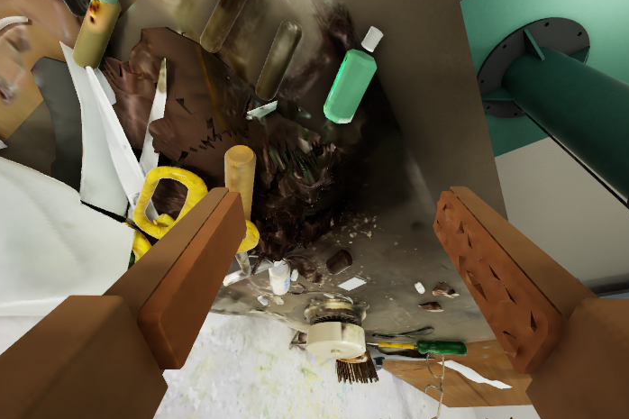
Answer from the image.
Input: Follow the gripper's pointing line: does it get within 44 millimetres of the olive brown cylinder seen at [218, 28]?
Output: No.
Input: Which way, up or down in its own camera frame, should the end effector shift to point directly at the point at [408, 277]? Use a full sentence.
Output: For pointing at the point at [408, 277], the required shift in the wrist image is down.
Input: Which way should the end effector shift to line up with the yellow handled scissors seen at [113, 132], left or right? Use a full sentence.
Output: For alignment with the yellow handled scissors seen at [113, 132], the direction of travel is left.
Input: How far should the hand move laterally to line up with the point at [408, 277], in mm? Use a full sentence.
Output: Centering the tool tip on the point at [408, 277] calls for a sideways translation of 123 millimetres to the right.
Input: Tell me whether the point at [35, 112] or the point at [411, 197] is closer to the end effector's fingertips. Use a full sentence.
Output: Of the point at [35, 112] and the point at [411, 197], the one the claw is nearest to is the point at [411, 197].
